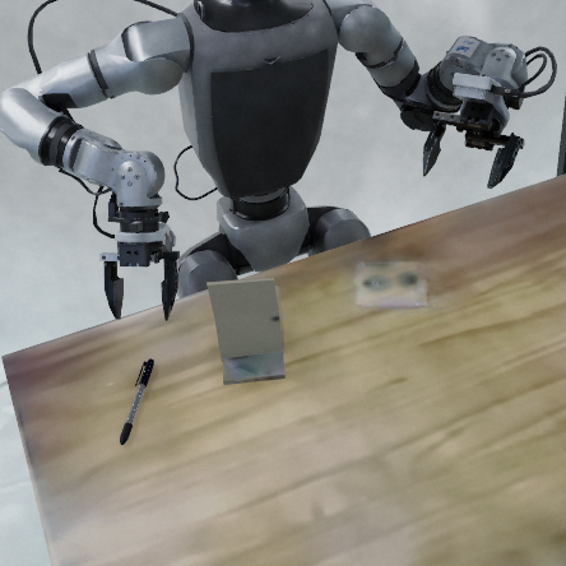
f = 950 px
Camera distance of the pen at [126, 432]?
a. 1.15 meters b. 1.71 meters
a.
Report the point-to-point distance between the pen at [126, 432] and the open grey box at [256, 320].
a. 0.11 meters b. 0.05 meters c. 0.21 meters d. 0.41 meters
c.
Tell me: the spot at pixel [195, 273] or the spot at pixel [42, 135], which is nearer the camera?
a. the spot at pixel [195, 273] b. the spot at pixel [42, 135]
b.
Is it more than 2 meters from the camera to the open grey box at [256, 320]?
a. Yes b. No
b.
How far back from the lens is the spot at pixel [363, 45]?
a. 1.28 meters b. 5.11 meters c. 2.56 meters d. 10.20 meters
a.
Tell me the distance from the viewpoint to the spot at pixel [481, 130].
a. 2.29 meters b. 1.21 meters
b.
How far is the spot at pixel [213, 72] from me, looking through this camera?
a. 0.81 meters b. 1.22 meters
b.
